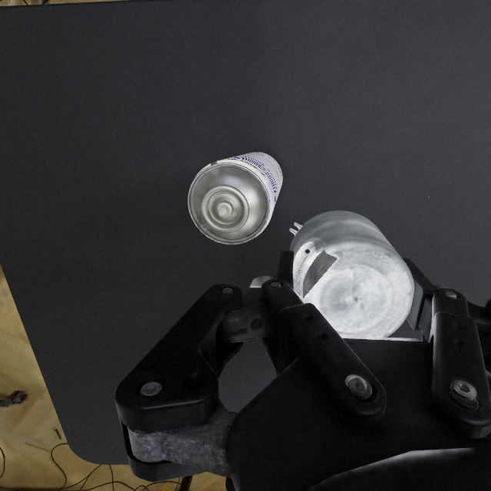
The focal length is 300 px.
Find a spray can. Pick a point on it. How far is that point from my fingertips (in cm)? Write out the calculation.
Where the fingertips would meet: pixel (341, 266), depth ≈ 17.0 cm
Spray can: pixel (252, 188), depth ≈ 19.7 cm
Ahead = object depth − fingertip depth = 19.7 − 17.0 = 2.7 cm
Right of the fingertips ≈ -5.4 cm
Down from the fingertips ≈ -5.0 cm
Distance = √(ahead² + right² + down²) = √(2.7² + (-5.4)² + (-5.0)²) = 7.8 cm
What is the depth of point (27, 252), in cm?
40.4
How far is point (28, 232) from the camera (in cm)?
39.4
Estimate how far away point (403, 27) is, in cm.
30.9
